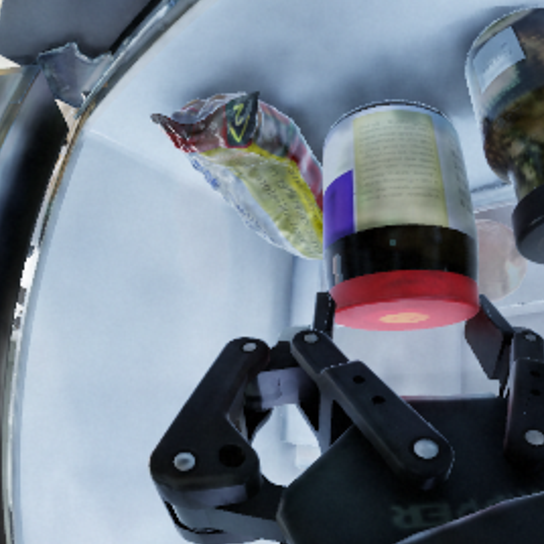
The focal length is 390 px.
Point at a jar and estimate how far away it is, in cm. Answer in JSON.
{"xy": [404, 224], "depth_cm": 13.4}
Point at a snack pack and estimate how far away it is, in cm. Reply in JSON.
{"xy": [277, 179], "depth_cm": 19.8}
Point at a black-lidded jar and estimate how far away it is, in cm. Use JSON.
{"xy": [526, 59], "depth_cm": 10.6}
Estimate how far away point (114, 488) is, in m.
0.17
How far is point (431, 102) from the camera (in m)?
0.18
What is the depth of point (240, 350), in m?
0.11
